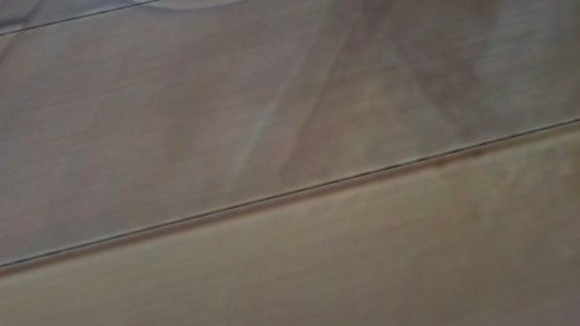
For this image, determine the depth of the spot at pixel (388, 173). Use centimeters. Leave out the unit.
17.5
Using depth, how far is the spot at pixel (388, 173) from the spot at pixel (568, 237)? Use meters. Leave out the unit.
0.040
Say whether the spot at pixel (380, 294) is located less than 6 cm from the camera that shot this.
nope
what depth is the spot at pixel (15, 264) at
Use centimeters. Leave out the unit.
17.0
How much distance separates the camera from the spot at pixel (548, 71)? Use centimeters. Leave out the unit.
19.3
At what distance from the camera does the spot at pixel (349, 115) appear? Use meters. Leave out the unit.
0.191
